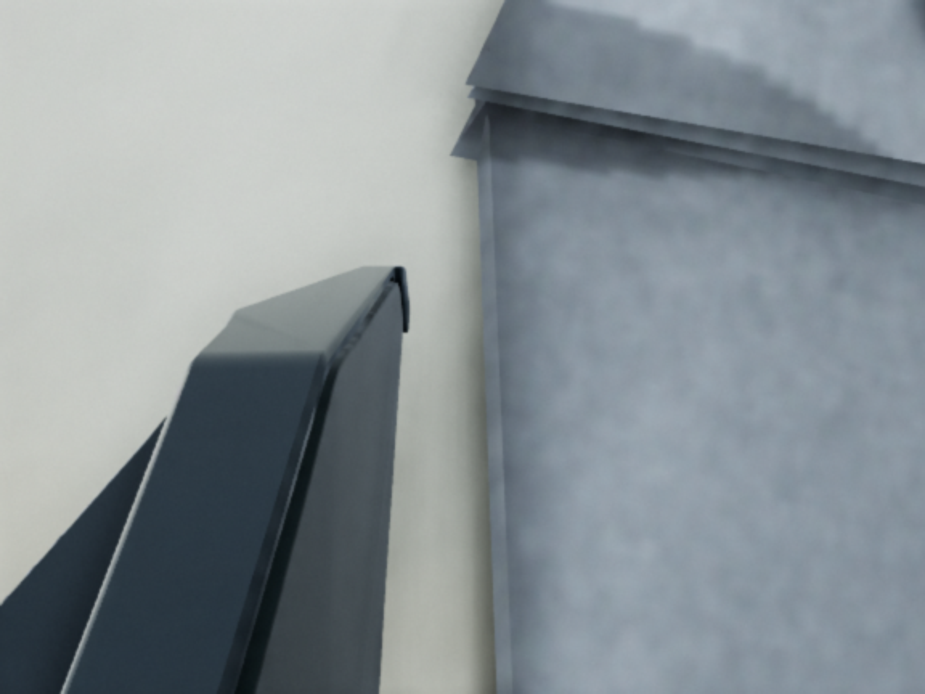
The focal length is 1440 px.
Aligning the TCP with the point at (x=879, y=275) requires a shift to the right.
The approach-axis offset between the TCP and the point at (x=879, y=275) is 3.1 cm.
